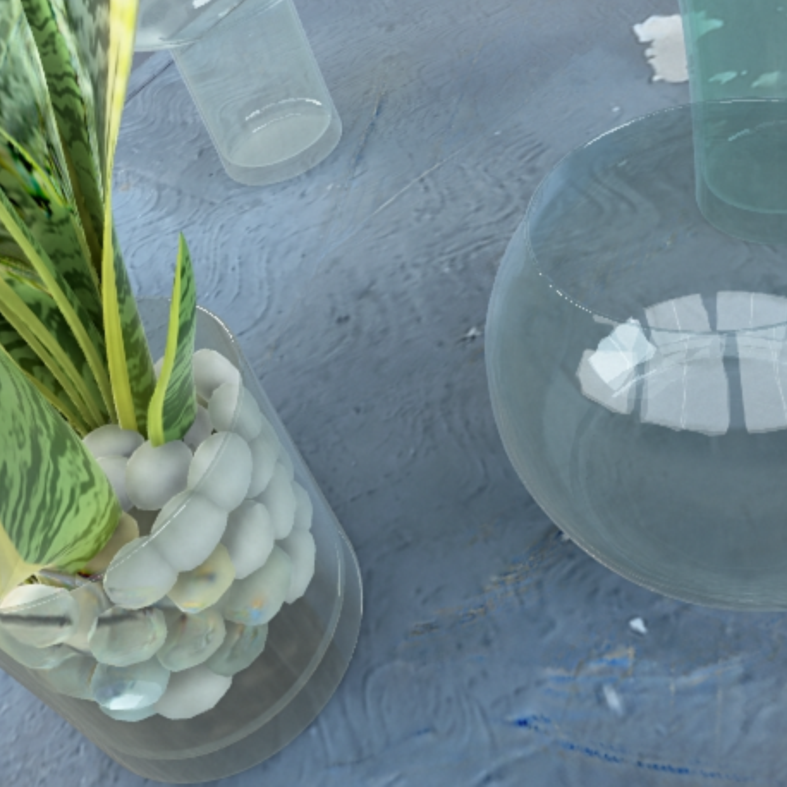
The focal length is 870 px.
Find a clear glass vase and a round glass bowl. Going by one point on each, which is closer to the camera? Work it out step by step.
Clear glass vase: pixel (272, 610), depth ≈ 29.8 cm
Round glass bowl: pixel (765, 363), depth ≈ 22.5 cm
Compare the depths: 22.5 < 29.8
Answer: round glass bowl
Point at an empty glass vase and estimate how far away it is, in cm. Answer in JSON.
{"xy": [274, 131], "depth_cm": 61.3}
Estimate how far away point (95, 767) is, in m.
0.352
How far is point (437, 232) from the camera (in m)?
0.534
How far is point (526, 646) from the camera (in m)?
0.330
